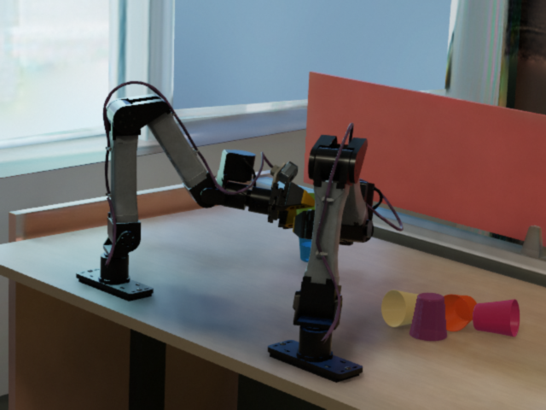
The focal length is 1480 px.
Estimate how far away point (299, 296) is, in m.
2.809
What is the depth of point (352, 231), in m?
3.024
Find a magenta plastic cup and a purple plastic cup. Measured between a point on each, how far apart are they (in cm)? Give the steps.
Magenta plastic cup: pixel (488, 313), depth ~ 305.5 cm
Purple plastic cup: pixel (435, 320), depth ~ 301.1 cm
Gap in the image plane ~ 11.5 cm
Depth gap = 305.5 - 301.1 = 4.4 cm
Distance = sqrt(gap in the image plane**2 + depth gap**2) = sqrt(11.5**2 + 4.4**2) = 12.3 cm
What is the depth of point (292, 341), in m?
2.918
